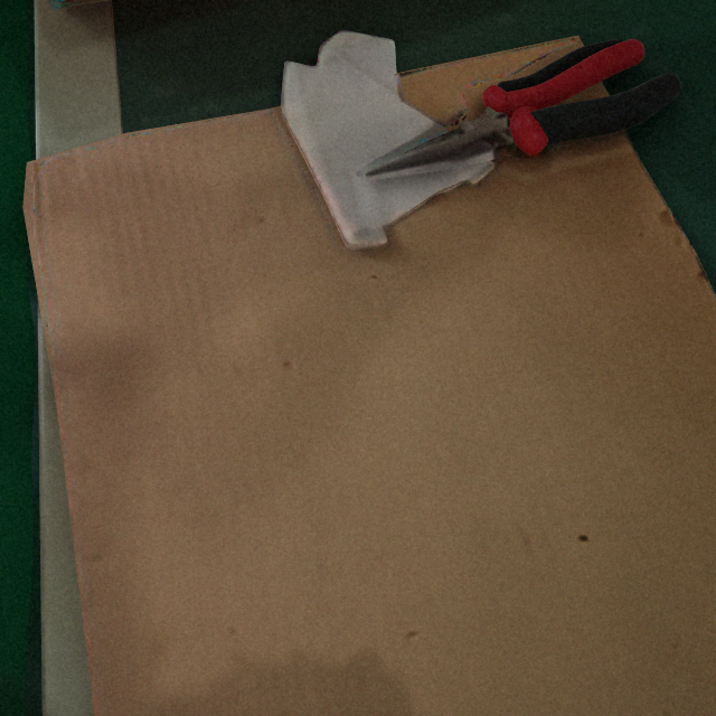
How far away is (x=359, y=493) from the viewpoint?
29.3 centimetres

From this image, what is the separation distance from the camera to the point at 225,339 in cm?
32.6

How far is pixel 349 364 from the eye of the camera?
32.1 cm

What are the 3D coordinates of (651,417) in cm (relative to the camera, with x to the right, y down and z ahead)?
(11.4, 2.3, 30.9)

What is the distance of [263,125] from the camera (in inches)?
15.19

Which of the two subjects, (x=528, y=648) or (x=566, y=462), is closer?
(x=528, y=648)

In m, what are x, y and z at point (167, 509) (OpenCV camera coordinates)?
(-0.070, 0.055, 0.291)

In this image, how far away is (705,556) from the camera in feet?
0.925

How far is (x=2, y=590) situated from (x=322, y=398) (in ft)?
0.441

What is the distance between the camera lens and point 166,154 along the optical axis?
0.377 m

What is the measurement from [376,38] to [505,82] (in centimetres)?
7.7

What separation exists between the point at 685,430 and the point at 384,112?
203 millimetres

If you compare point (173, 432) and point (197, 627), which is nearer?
point (197, 627)

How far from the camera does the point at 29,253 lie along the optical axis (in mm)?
352

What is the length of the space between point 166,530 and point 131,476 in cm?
2.6

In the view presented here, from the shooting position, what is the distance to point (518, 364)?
320 mm

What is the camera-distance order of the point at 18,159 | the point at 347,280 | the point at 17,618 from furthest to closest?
the point at 18,159
the point at 347,280
the point at 17,618

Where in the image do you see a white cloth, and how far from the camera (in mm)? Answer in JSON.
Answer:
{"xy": [361, 116], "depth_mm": 386}
